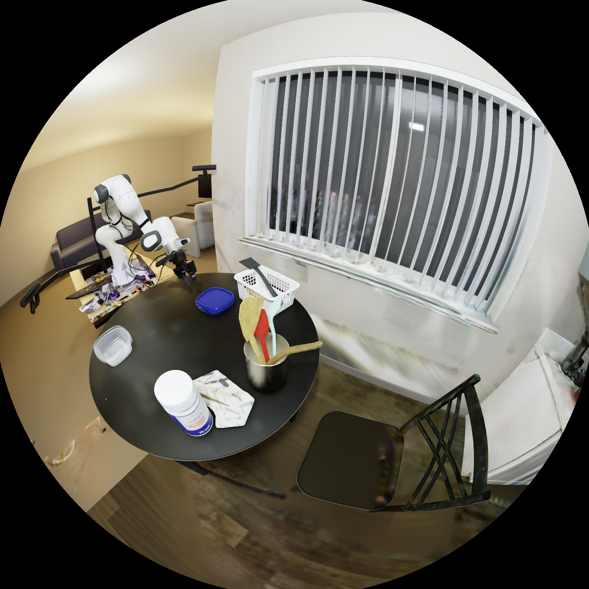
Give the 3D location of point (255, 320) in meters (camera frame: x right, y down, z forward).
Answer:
(-0.116, 0.077, 0.604)

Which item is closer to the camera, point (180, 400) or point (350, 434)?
point (180, 400)

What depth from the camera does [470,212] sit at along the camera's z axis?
0.748 m

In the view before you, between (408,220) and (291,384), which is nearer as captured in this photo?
(291,384)

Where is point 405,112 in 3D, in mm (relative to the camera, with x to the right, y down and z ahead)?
(565, -932, 662)

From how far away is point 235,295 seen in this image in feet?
3.498

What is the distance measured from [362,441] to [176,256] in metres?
1.147

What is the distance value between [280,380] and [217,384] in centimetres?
21.4

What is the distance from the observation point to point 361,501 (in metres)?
0.473

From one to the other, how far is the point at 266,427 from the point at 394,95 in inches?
60.84

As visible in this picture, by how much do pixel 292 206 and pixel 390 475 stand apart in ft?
5.080

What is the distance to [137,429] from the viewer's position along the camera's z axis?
0.415m

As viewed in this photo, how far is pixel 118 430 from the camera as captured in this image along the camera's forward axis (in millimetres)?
386

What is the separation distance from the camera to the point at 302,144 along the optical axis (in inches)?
40.43

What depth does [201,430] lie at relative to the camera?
44.5 cm

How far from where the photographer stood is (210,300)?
969mm

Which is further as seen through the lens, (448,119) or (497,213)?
(497,213)
